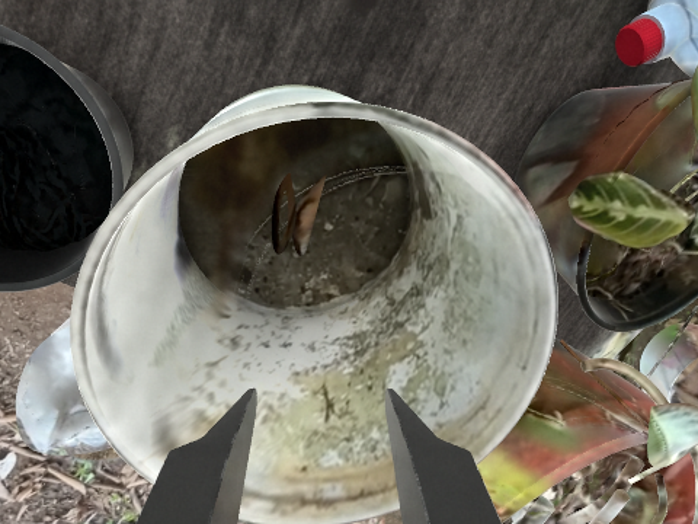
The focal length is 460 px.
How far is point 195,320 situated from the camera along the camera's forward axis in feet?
0.956

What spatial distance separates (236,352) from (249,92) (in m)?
0.181

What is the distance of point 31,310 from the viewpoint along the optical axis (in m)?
1.072

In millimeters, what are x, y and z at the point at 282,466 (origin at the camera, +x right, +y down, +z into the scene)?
(-33, 103, 227)

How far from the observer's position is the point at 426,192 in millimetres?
308

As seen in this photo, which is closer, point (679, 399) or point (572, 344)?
point (572, 344)

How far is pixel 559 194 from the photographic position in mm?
327

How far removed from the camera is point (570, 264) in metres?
0.320

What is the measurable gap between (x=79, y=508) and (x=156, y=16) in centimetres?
150.7

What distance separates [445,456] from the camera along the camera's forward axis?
92mm

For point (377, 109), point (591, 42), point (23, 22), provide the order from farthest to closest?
point (591, 42) → point (23, 22) → point (377, 109)

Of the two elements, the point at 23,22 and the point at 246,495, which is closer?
the point at 246,495

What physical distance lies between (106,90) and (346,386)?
0.255 meters

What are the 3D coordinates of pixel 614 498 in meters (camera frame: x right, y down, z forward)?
(0.143, 0.127, 0.254)

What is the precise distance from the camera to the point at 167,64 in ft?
0.994

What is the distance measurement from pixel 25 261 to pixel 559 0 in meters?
0.403

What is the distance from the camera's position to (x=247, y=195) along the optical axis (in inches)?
13.17

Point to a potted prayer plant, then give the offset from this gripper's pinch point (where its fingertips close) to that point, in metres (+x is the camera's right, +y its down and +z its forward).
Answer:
[605, 204], offset (0.161, -0.072, 0.154)
